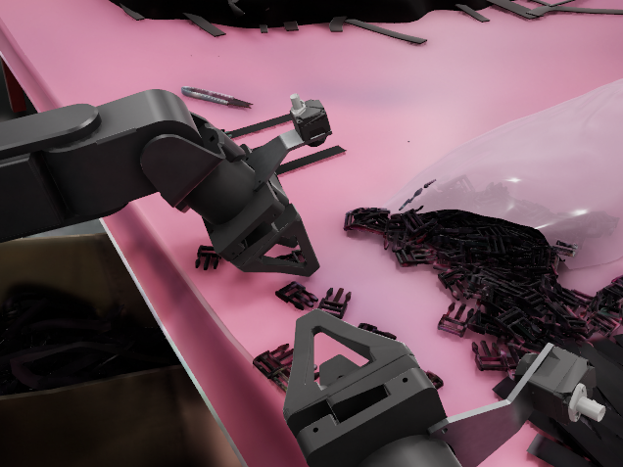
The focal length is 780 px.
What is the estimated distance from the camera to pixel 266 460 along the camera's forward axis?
0.569 meters

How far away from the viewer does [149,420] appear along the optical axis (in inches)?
30.97

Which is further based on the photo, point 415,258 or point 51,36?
point 51,36

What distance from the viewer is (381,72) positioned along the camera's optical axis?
1079 millimetres

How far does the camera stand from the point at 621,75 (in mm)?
1085

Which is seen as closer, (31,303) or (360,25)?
(31,303)

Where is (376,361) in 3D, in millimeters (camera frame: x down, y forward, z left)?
(60, 368, -31)

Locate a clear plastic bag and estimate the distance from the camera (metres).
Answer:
[619, 149], 0.813 metres

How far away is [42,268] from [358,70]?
19.43 inches

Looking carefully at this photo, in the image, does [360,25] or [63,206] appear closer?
[63,206]

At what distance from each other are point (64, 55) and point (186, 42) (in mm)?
175

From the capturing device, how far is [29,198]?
1.877ft

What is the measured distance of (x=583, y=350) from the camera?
0.612 m

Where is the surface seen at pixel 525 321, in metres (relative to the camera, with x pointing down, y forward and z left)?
(0.070, 0.619, -0.169)

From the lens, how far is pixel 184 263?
28.03 inches

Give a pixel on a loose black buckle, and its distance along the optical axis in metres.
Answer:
(342, 305), 0.659 metres

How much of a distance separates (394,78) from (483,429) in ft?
2.488

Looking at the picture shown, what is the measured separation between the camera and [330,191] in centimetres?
82.0

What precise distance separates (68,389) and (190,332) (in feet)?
0.498
